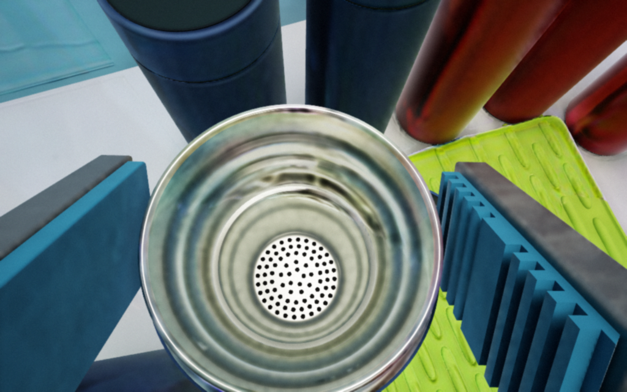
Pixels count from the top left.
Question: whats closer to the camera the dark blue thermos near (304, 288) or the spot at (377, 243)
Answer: The spot at (377, 243)

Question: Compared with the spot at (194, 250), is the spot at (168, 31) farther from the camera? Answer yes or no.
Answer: Yes

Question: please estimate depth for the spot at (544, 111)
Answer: ~0.354 m

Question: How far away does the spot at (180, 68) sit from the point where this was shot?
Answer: ~0.151 m

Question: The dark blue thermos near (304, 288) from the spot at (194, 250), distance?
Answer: ~0.042 m

